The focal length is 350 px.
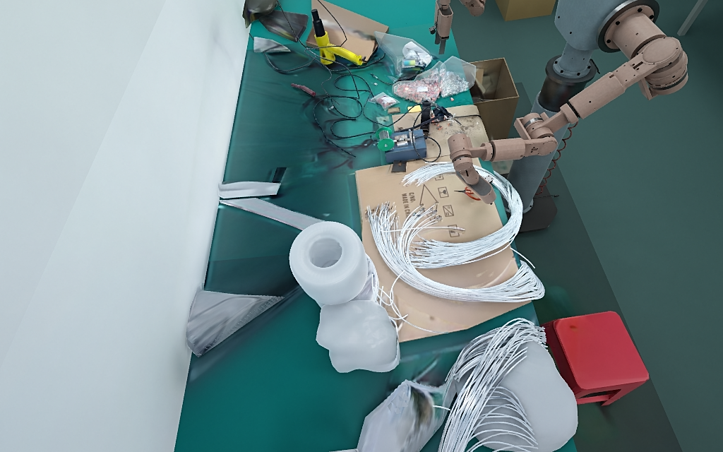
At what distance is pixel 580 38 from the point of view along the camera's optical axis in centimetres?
118.8

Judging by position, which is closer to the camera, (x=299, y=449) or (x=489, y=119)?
(x=299, y=449)

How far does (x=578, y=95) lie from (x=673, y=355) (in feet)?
4.874

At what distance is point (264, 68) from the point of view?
2062mm

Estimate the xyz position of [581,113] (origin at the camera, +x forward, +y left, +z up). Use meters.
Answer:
(1.034, -0.655, 0.336)

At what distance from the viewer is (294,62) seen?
2.056 meters

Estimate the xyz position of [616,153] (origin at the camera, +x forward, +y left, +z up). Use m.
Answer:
(2.333, -1.716, 0.486)

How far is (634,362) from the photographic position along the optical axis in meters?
1.289

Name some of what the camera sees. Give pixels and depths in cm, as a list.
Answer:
- crumpled bag [395,429]: 97.0 cm
- clear plastic bag [403,47]: 190.8 cm
- red plastic stool [585,359]: 131.3 cm
- blue soldering station [416,143]: 150.3 cm

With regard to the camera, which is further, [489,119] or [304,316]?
[489,119]

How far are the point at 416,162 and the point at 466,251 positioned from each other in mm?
488

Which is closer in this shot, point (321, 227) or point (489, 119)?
point (321, 227)

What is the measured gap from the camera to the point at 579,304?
186.1 cm

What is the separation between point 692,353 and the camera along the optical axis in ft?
5.506

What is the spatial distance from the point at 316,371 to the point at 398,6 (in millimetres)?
2220

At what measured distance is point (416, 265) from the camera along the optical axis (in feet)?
4.164

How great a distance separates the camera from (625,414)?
158.6cm

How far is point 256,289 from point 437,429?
774mm
